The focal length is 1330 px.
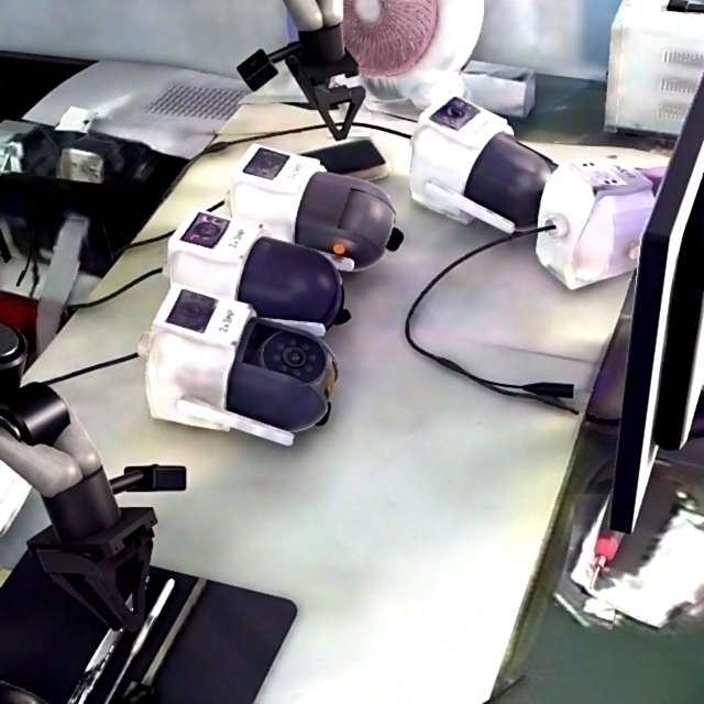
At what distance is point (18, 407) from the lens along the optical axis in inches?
43.16

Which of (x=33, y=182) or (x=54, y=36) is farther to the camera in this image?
(x=54, y=36)

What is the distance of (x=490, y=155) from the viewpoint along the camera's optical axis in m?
1.62

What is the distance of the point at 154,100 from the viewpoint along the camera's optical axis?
213.8cm

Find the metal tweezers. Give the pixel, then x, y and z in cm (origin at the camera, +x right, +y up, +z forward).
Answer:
(105,656), at (-22.3, -27.4, 120.1)

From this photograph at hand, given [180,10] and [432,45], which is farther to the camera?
[180,10]

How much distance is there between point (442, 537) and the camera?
1299 millimetres

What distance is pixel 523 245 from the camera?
1662 millimetres

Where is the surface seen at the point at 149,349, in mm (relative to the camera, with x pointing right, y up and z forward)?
(-210, 3, 1377)

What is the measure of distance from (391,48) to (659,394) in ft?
2.87

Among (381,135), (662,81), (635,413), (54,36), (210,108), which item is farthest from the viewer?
(54,36)

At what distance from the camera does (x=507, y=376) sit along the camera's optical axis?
1.47m

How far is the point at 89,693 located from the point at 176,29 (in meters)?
1.30

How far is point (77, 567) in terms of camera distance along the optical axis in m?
1.11

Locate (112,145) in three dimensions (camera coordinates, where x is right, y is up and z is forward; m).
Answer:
(-0.370, 0.319, 2.057)

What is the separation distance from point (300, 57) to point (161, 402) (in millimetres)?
547

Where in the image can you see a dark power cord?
[546, 400]

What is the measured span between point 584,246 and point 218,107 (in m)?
0.81

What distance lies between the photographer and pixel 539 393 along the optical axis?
4.724 feet
